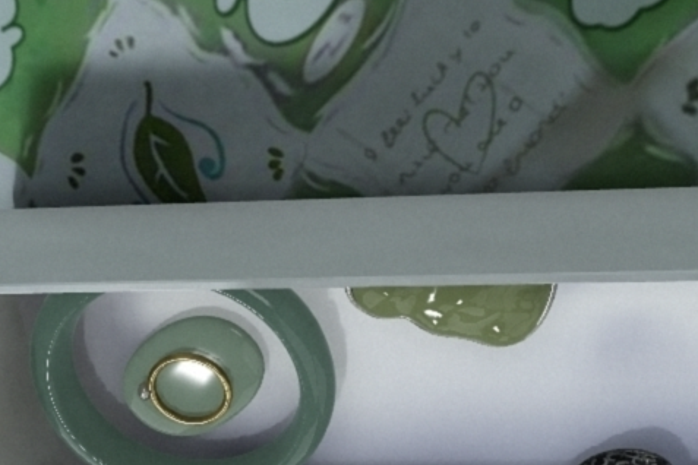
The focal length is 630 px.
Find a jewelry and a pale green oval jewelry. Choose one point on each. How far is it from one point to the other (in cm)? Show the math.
Jewelry: at (142, 391), depth ~ 14.7 cm
Pale green oval jewelry: at (223, 344), depth ~ 14.4 cm
Offset in the image plane ~ 2.2 cm
Depth offset = 14.7 - 14.4 = 0.3 cm
Distance = sqrt(offset in the image plane**2 + depth offset**2) = sqrt(2.2**2 + 0.3**2) = 2.2 cm
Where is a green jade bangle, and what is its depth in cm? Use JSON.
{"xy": [47, 367], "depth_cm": 14.2}
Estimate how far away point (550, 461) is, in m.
0.16
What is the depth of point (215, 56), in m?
0.13
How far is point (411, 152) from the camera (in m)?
0.14
